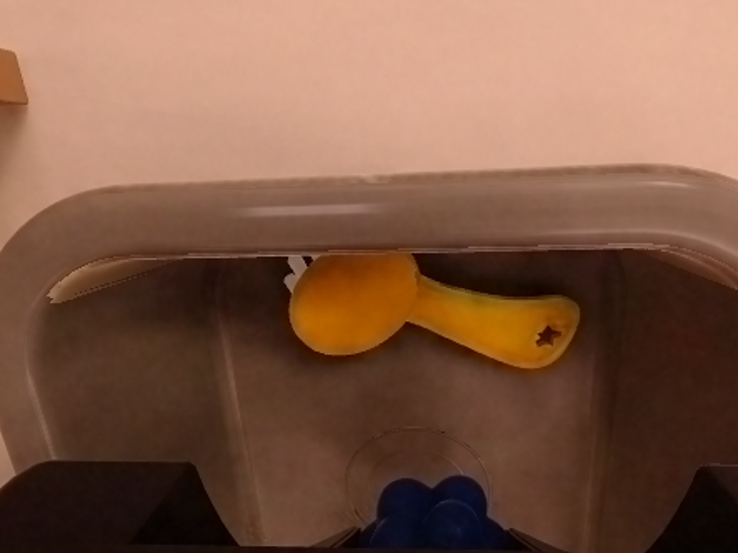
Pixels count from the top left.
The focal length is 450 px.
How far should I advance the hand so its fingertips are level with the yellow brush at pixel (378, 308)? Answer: approx. 0.011 meters
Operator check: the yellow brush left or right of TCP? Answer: left
